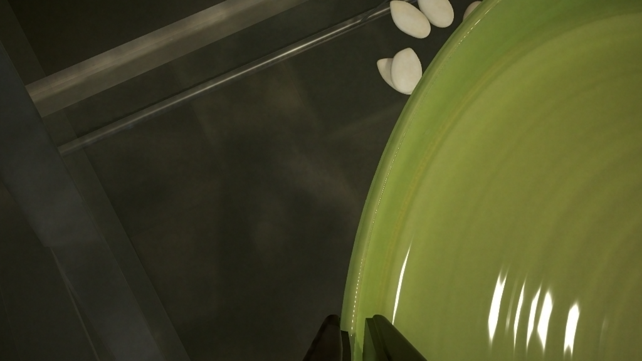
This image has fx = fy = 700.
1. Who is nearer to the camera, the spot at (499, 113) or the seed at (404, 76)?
spot at (499, 113)
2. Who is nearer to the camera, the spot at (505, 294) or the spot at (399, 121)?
spot at (399, 121)
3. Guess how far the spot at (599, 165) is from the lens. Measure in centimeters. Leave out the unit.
13.9
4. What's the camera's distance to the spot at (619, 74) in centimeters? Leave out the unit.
14.6
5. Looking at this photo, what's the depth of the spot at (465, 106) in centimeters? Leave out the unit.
13.1
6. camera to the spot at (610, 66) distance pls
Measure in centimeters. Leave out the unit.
14.6
